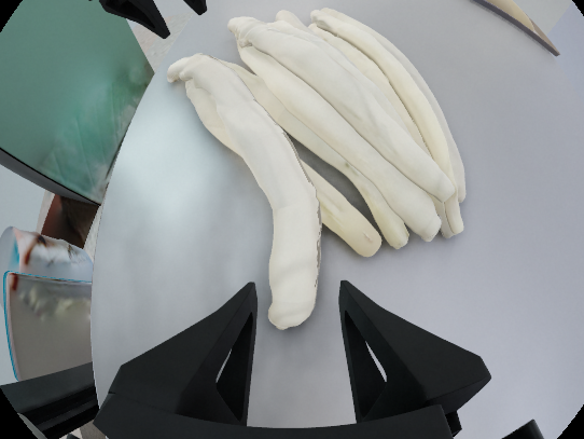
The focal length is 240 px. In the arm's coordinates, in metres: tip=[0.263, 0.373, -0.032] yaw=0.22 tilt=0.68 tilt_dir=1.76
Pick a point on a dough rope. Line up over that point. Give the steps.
Dough rope: at (302, 105)
Going straight down, the gripper lands at: (295, 287)
Error right in the image ≈ 0.009 m
Error up in the image ≈ 0.150 m
Image right, in the arm's axes = (cos(yaw), sin(yaw)) = (cos(0.22), sin(0.22)) = (0.976, 0.218)
Image up, in the arm's axes = (-sin(yaw), cos(yaw)) = (-0.218, 0.976)
Move = error right × image right + error up × image up = 0.009 × (0.976, 0.218) + 0.150 × (-0.218, 0.976) = (-0.024, 0.148) m
Target = tip + move = (0.263, 0.373) + (-0.024, 0.148) = (0.239, 0.521) m
Length of the move = √((-0.024)² + 0.148²) = 0.150 m
Lined up already (within 0.02 m)? 0.150 ≥ 0.02, so no
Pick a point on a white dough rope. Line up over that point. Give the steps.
White dough rope: at (351, 108)
Going straight down, the gripper lands at: (295, 287)
Error right in the image ≈ 0.047 m
Error up in the image ≈ 0.134 m
Image right, in the arm's axes = (cos(yaw), sin(yaw)) = (cos(0.22), sin(0.22)) = (0.976, 0.218)
Image up, in the arm's axes = (-sin(yaw), cos(yaw)) = (-0.218, 0.976)
Move = error right × image right + error up × image up = 0.047 × (0.976, 0.218) + 0.134 × (-0.218, 0.976) = (0.017, 0.141) m
Target = tip + move = (0.263, 0.373) + (0.017, 0.141) = (0.280, 0.514) m
Length of the move = √(0.017² + 0.141²) = 0.142 m
Lined up already (within 0.02 m)? 0.142 ≥ 0.02, so no
